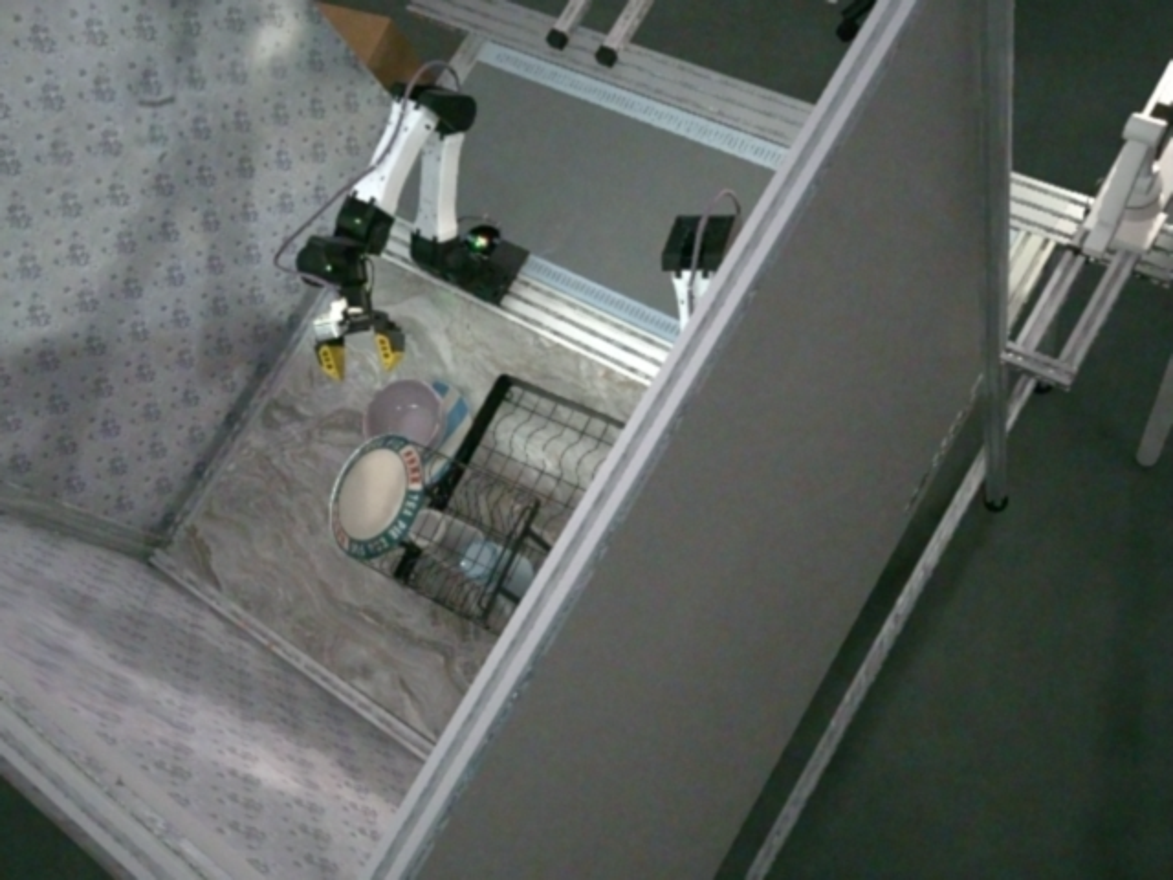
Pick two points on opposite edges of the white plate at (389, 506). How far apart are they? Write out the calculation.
Physical size ≈ 19.9 cm
Edges: (348, 555), (406, 438)
Size in the image = sqrt((406 - 348)^2 + (555 - 438)^2) = 131 px
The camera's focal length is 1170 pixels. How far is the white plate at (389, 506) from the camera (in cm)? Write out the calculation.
Depth = focal length * physical size / size in the image = 1170 * 19.9 / 131 = 177.7 cm
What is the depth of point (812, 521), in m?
1.373
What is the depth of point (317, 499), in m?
2.170
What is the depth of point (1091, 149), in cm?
272.3
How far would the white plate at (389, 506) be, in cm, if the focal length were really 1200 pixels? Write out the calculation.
Depth = focal length * physical size / size in the image = 1200 * 19.9 / 131 = 182.3 cm
